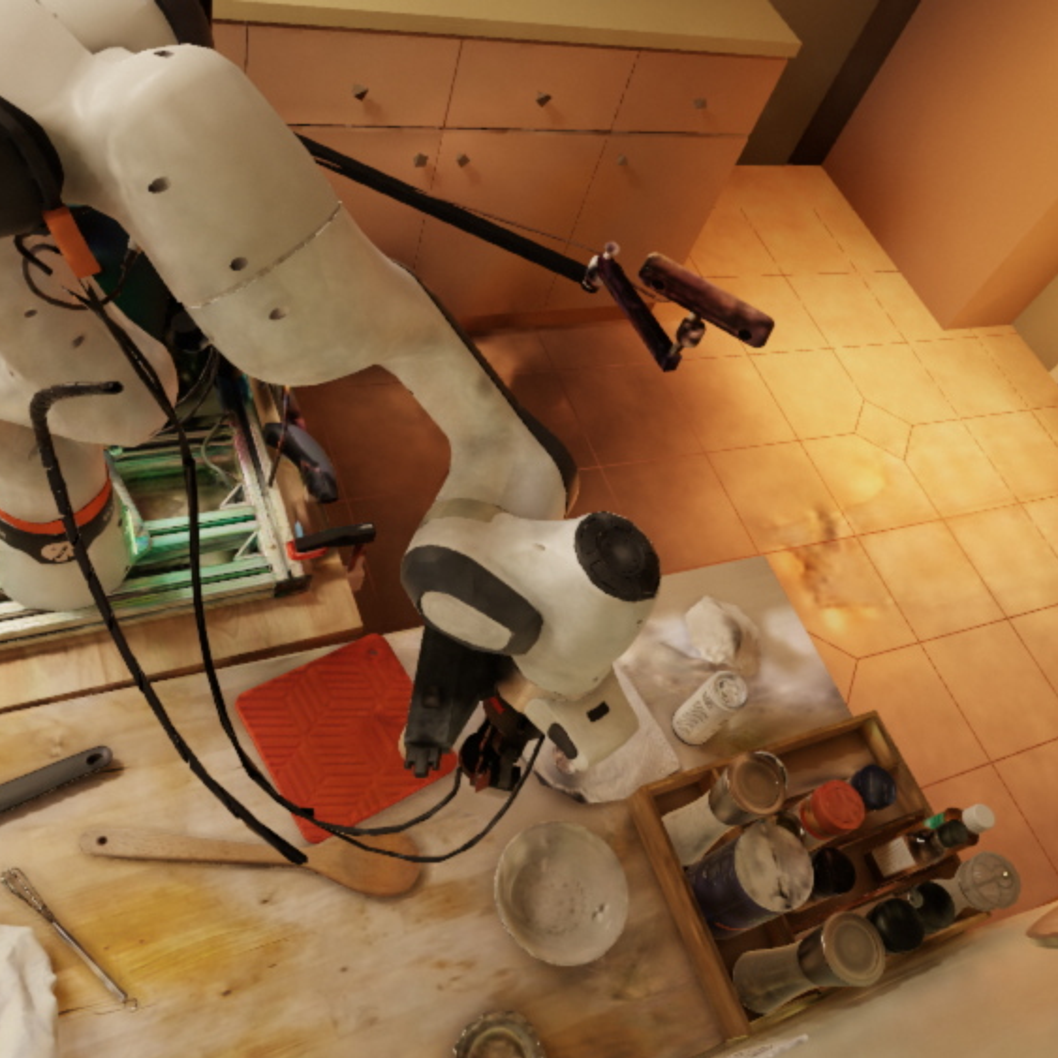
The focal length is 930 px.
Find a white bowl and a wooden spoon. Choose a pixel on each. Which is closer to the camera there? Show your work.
White bowl: at (574, 897), depth ≈ 99.8 cm
Wooden spoon: at (104, 842), depth ≈ 89.4 cm
Depths: 89.4 < 99.8
Closer to the camera: wooden spoon
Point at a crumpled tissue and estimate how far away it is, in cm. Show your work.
Position in the image: (715, 632)
Edge pixels: (693, 605), (759, 670)
Apparent span = √((759 − 693)² + (670 − 605)²) = 93 px
True span ≈ 12.1 cm
Distance from the camera = focal length × true span / apparent span = 930 × 12.1 / 93 = 121.0 cm
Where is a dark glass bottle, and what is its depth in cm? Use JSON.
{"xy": [902, 850], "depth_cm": 105.7}
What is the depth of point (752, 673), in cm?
121.7
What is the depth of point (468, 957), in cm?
94.0
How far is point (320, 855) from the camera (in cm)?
94.2
